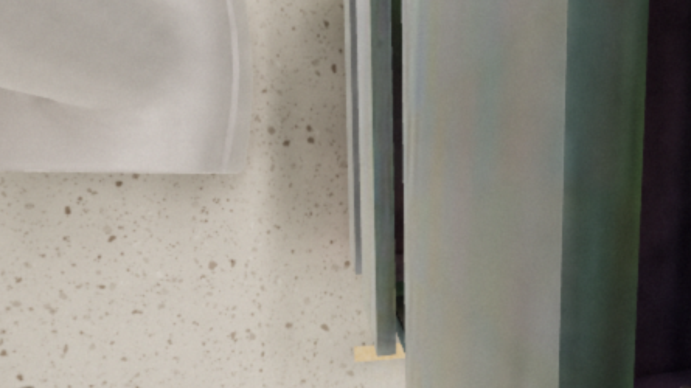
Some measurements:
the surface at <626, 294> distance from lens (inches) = 2.9
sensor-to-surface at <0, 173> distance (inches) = 31.3
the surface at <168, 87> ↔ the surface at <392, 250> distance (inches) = 14.6
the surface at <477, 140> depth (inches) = 4.4
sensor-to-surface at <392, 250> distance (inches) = 14.4
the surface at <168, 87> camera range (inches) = 19.8
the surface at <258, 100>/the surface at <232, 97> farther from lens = surface at <258, 100>
